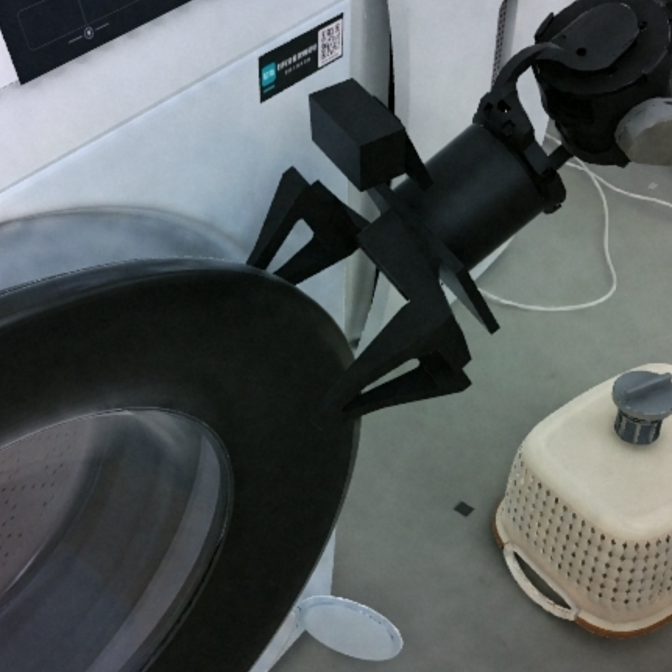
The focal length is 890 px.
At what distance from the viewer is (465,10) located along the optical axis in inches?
34.89

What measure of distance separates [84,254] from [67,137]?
0.242 ft

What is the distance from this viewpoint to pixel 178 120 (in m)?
0.409

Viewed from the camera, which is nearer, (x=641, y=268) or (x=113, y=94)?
(x=113, y=94)

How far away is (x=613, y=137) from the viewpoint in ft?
1.449

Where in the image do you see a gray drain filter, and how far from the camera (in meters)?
(632, 403), 0.912 meters

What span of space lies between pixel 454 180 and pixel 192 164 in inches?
4.98

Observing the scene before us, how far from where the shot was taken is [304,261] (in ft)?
1.620

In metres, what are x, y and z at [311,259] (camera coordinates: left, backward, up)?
(0.014, -0.494, 0.042)

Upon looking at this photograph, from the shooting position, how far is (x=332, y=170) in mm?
534

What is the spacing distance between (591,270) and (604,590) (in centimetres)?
60.3

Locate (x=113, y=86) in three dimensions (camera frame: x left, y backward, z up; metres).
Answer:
(0.093, -0.372, 0.104)

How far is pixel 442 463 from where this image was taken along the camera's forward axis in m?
1.129

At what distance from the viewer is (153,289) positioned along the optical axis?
364 mm

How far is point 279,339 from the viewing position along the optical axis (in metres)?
0.456

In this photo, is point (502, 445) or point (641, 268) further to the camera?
point (641, 268)

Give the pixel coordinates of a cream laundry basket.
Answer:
(591, 456)

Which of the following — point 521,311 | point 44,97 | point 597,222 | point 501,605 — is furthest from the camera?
point 597,222

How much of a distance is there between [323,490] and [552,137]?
1181mm
